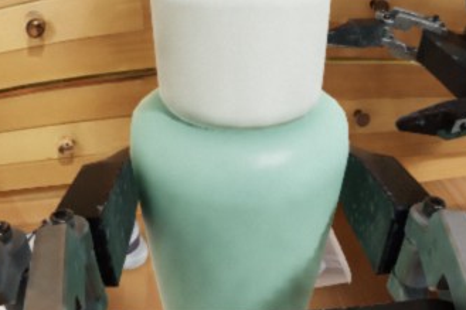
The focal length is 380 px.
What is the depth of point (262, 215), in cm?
8.6
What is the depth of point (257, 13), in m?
0.067
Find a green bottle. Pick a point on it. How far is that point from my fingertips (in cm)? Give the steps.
Where the fingertips would meet: at (234, 142), depth ≈ 13.6 cm
Green bottle: at (259, 99), depth ≈ 7.9 cm
Ahead = object depth - fingertip depth = 7.9 - 13.6 = -5.7 cm
Right of the fingertips ≈ 0.2 cm
Down from the fingertips ≈ -0.3 cm
Total distance = √(ahead² + right² + down²) = √((-5.7)² + 0.2² + (-0.3)²) = 5.7 cm
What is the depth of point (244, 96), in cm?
7.8
